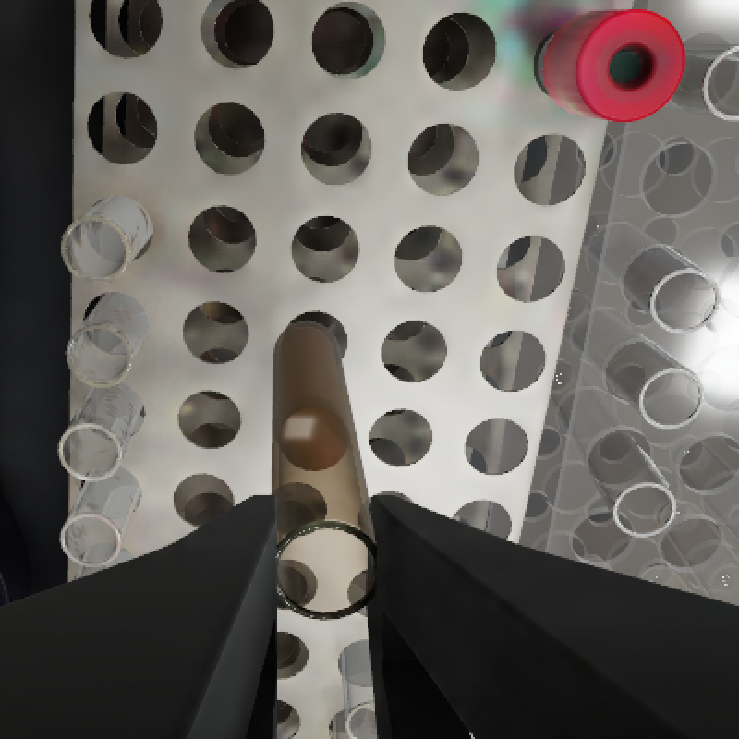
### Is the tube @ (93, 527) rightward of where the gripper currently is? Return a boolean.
False

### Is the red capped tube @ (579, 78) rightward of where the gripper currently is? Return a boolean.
True

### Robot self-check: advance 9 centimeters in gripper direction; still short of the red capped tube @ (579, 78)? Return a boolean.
False

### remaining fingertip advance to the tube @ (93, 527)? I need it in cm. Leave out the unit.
7.2

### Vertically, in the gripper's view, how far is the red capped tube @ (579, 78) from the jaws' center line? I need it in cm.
up: 4.8

